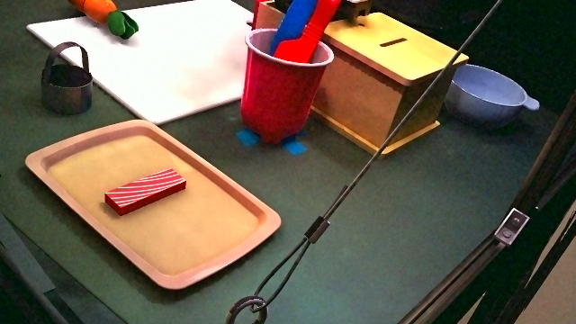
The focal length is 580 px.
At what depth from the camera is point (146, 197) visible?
0.534 m

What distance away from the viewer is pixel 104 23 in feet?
2.696

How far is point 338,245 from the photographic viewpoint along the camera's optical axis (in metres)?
0.562

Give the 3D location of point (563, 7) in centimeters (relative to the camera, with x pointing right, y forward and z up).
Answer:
(51.5, 108.4, 28.8)

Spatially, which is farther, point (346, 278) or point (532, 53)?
point (532, 53)

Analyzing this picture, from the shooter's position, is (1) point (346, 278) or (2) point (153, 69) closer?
(1) point (346, 278)

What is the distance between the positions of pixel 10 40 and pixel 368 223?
0.512 m

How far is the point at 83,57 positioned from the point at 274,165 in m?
0.244

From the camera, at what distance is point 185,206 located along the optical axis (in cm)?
55.3

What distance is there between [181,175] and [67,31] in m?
0.333

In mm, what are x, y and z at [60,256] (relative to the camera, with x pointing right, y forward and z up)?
(-185, 474, -77)

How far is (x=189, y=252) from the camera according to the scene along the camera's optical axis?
1.657 feet

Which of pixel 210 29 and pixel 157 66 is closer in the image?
pixel 157 66

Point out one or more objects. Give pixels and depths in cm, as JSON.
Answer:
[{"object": "red cup", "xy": [271, 83], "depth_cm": 62.8}, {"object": "tray", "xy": [182, 246], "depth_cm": 50.9}, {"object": "metal biscuit cutter", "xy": [76, 97], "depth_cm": 63.0}, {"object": "round container", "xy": [487, 109], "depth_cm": 79.3}]

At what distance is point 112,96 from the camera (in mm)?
684

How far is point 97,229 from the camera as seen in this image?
1.611ft

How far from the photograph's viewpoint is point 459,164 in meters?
0.740

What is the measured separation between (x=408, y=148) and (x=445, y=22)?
0.459 metres
